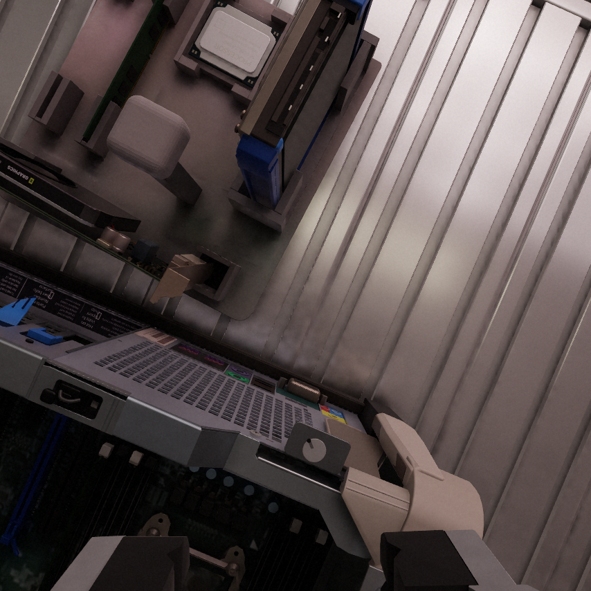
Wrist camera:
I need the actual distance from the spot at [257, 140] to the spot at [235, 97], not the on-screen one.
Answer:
Around 164 millimeters.
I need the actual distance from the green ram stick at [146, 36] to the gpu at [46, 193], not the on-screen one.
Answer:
Around 137 millimeters.
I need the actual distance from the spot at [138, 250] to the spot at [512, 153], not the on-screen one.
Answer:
Around 279 millimeters.
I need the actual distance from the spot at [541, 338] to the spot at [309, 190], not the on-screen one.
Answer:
Around 205 millimeters.
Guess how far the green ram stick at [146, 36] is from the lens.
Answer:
Around 340 millimeters.
